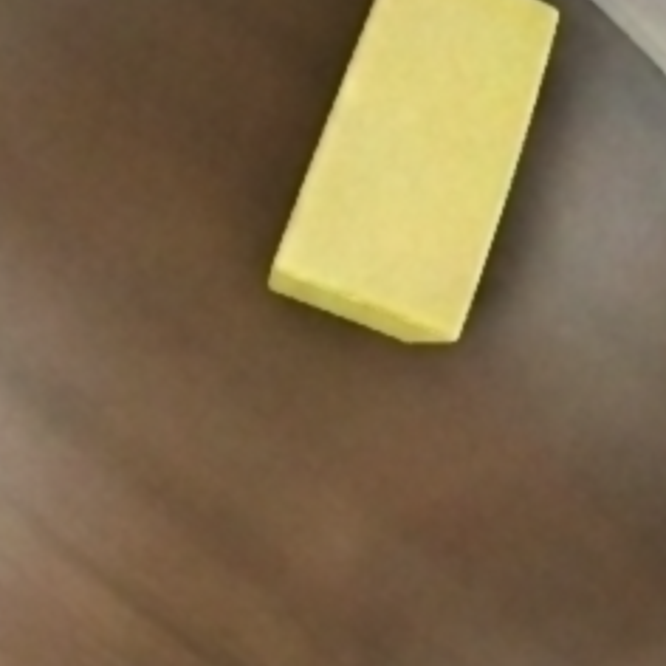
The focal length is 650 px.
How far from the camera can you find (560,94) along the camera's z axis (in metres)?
0.129

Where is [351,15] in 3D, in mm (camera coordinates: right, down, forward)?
(5, -66, 124)

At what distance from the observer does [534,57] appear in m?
0.097

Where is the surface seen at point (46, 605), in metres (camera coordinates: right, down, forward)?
(-0.058, 0.054, 0.113)

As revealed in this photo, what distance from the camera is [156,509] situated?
116mm

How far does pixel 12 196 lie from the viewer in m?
0.114

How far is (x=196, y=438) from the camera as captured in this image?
0.118 m

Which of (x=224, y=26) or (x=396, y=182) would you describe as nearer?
(x=396, y=182)

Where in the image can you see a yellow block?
[444,52]

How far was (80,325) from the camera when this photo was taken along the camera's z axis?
0.379ft

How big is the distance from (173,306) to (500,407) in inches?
2.60

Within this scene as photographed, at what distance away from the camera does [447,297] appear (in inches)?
3.70

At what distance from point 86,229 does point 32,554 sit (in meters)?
0.065

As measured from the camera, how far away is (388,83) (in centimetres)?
9.4

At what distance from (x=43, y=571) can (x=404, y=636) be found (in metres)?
0.076

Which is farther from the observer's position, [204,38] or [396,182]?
[204,38]

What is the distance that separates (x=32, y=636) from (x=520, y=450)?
0.108 metres
